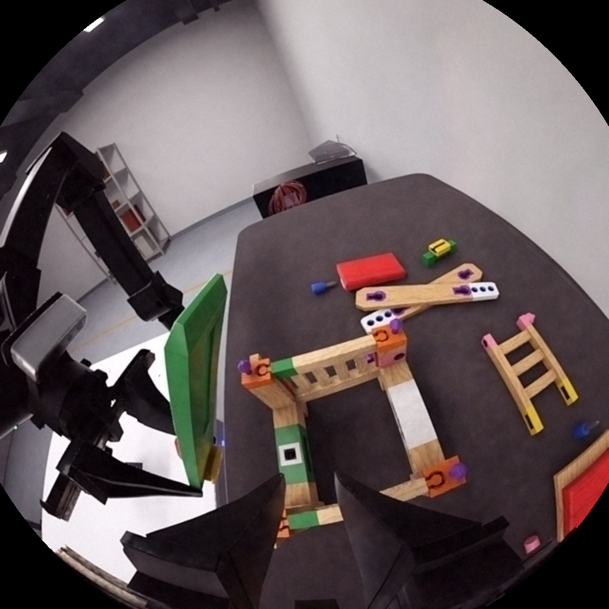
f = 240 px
The distance separating the red rectangular block near column 385, row 272 and the long green board near column 195, row 376 is roughly 402 mm.
Seen from the camera, the red rectangular block near column 385, row 272 lies at a depth of 419 mm.
The depth of the long green board near column 195, row 376 is 69 mm.
The z-distance from the camera to the spot at pixel column 488, row 340 is 274 mm.
Measured from the camera, the spot at pixel column 317, row 386 is 275 mm away.
From where the picture was taken, the long flat wooden plank near column 436, row 292 is about 358 mm away.
